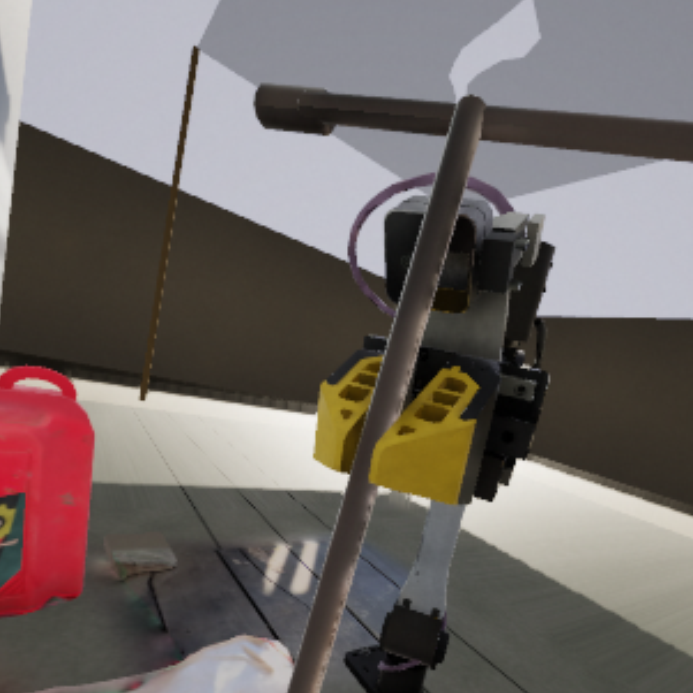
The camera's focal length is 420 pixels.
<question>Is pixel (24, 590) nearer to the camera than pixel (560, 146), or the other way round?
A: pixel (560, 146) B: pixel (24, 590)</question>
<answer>A: pixel (560, 146)</answer>
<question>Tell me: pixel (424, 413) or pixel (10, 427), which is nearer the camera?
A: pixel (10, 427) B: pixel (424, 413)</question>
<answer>B: pixel (424, 413)</answer>
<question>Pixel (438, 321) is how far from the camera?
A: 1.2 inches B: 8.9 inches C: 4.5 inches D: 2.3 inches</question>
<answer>B: 8.9 inches</answer>
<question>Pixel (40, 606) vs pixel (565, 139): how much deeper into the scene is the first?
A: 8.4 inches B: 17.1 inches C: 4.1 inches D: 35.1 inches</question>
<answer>B: 17.1 inches</answer>
